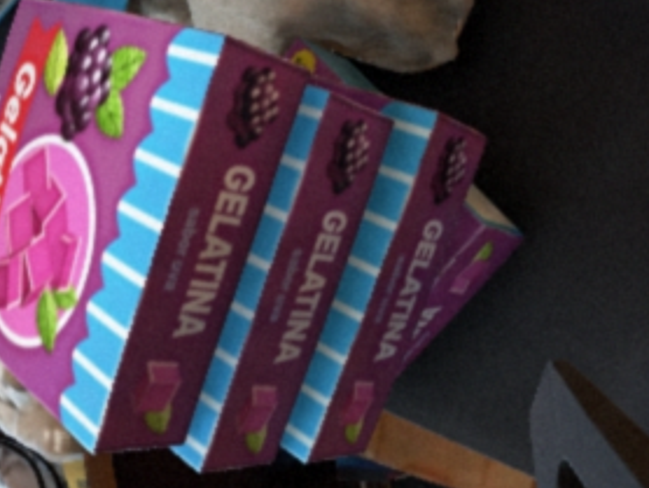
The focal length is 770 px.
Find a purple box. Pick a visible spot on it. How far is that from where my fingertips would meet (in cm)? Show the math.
Where the fingertips would meet: pixel (251, 391), depth ~ 11.4 cm
Purple box: pixel (360, 356), depth ~ 17.8 cm
Ahead = object depth - fingertip depth = 17.8 - 11.4 = 6.4 cm
Right of the fingertips ~ 2.2 cm
Down from the fingertips ~ 0.5 cm
Distance = sqrt(ahead**2 + right**2 + down**2) = sqrt(6.4**2 + 2.2**2 + 0.5**2) = 6.8 cm
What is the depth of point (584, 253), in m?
0.193
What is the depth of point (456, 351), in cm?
21.3
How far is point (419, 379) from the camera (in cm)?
22.0
